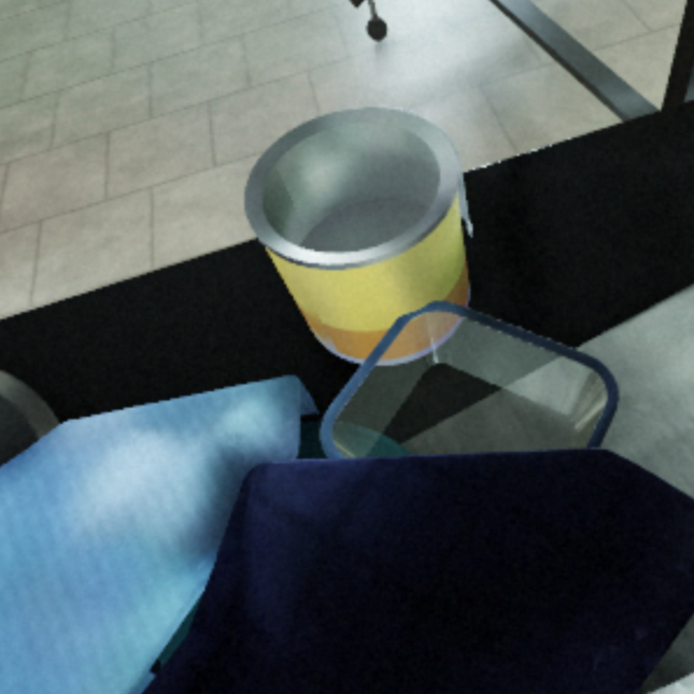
The open cylindrical container at column 357, row 222 appears at a camera distance of 250 mm.
The point at column 555, row 602 appears at a camera distance of 135 mm.
The point at column 259, row 129 appears at a camera distance of 1649 mm.
The point at column 660, row 550 appears at a camera distance of 136 mm.
The point at column 653, row 583 appears at a camera distance of 134 mm.
The point at column 369, row 543 appears at a camera distance of 155 mm.
